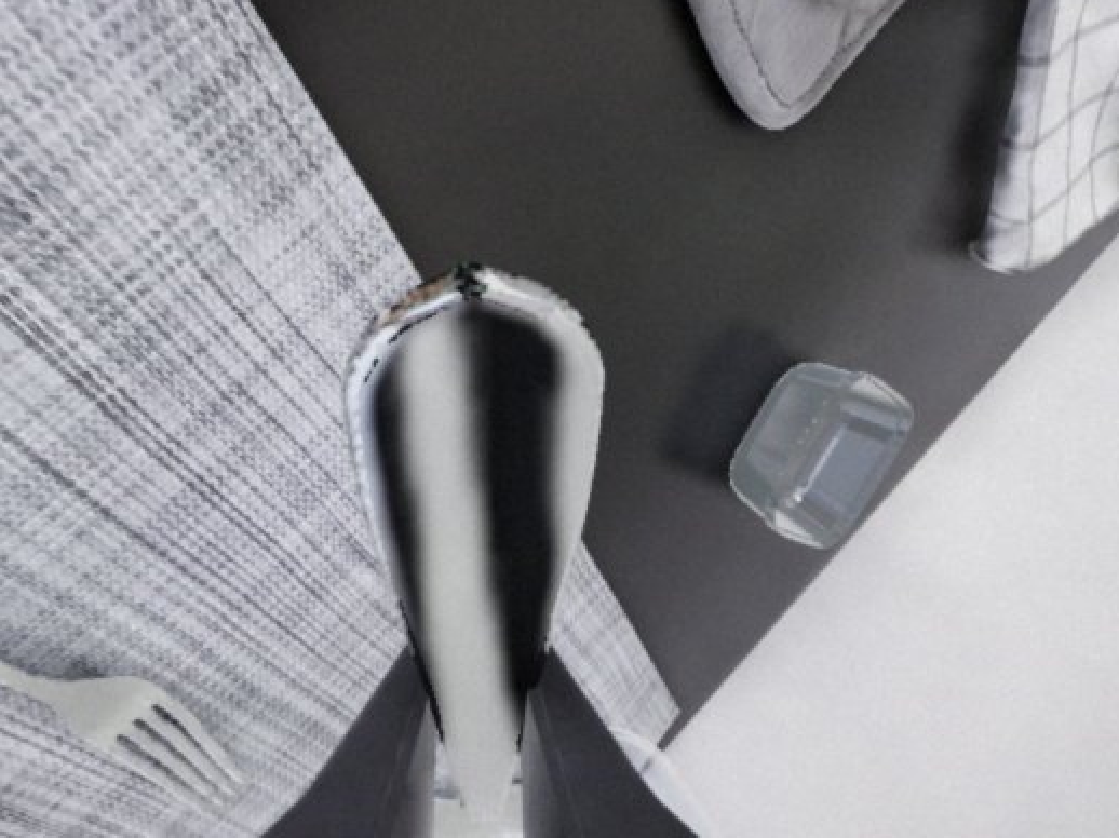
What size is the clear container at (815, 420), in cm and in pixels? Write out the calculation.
Actual size: about 7.4 cm
Edge pixels: (771, 526), (863, 373)
Size in pixels = sqrt((863 - 771)^2 + (526 - 373)^2) = 179 px
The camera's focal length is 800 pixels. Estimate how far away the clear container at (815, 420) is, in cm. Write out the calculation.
Depth = focal length * actual size / size in pixels = 800 * 7.4 / 179 = 33.1 cm
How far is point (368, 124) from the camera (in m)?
0.20
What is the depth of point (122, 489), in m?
0.21
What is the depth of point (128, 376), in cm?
19.4
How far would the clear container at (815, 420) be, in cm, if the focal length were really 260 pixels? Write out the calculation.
Depth = focal length * actual size / size in pixels = 260 * 7.4 / 179 = 10.7 cm
